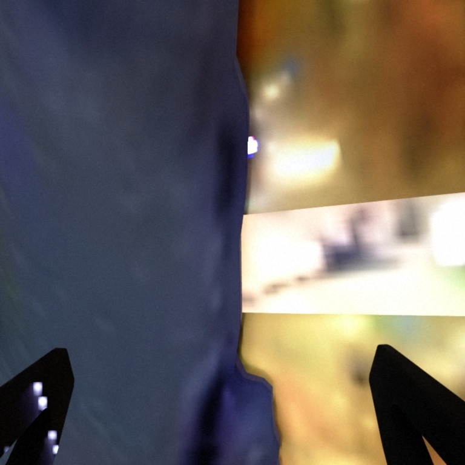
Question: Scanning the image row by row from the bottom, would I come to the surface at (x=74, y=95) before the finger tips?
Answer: no

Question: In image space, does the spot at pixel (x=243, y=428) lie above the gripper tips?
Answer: no

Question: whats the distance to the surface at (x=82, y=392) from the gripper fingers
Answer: about 9.9 cm

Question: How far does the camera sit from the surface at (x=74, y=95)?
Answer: about 12.7 cm

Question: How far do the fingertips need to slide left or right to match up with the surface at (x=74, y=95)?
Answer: 4.8 cm to the left

